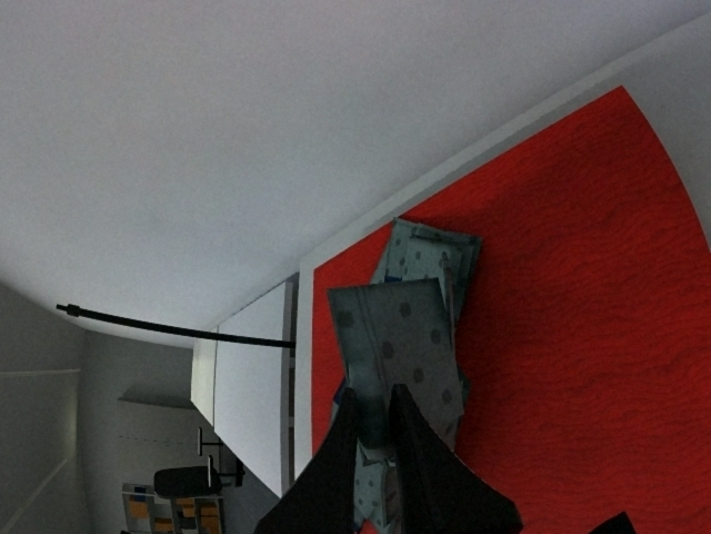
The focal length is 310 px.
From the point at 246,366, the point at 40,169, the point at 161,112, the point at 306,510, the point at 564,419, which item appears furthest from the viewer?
the point at 246,366

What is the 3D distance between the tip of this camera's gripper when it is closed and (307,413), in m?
0.56

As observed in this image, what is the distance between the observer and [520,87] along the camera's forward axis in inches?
11.00

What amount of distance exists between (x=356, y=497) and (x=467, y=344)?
0.23 metres

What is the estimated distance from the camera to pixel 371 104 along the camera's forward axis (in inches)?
12.87

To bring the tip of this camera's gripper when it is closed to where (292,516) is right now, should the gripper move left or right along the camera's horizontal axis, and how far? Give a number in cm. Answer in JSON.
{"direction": "left", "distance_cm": 2.0}

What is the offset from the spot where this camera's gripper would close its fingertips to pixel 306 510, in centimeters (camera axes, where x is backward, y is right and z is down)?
(6.0, -1.8, 0.0)

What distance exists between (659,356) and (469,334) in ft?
0.52

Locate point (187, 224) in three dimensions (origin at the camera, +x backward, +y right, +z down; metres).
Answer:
(-0.596, -0.366, -0.093)

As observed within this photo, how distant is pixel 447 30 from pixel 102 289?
1666mm

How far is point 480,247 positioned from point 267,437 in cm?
79.5

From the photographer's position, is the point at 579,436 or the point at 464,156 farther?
the point at 464,156

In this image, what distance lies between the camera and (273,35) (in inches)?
9.19

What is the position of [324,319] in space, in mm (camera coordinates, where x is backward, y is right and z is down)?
(-457, -46, 79)

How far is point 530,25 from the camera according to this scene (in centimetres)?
20.1

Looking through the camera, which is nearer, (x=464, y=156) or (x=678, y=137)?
(x=678, y=137)

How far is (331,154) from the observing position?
414 mm

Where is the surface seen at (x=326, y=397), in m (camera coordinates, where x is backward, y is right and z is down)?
(-0.411, -0.042, 0.187)

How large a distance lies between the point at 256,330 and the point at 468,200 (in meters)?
0.88

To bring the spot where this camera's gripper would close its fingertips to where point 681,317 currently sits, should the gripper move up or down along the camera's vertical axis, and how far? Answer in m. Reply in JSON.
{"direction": "up", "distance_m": 0.025}

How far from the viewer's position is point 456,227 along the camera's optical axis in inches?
11.19

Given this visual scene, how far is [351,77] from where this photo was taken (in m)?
0.29

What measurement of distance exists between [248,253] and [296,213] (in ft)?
0.83

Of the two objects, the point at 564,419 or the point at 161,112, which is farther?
the point at 161,112

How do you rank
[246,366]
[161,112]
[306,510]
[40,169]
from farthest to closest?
[246,366] > [40,169] > [161,112] > [306,510]

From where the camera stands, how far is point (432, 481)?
0.06 metres

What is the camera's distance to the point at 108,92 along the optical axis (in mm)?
254
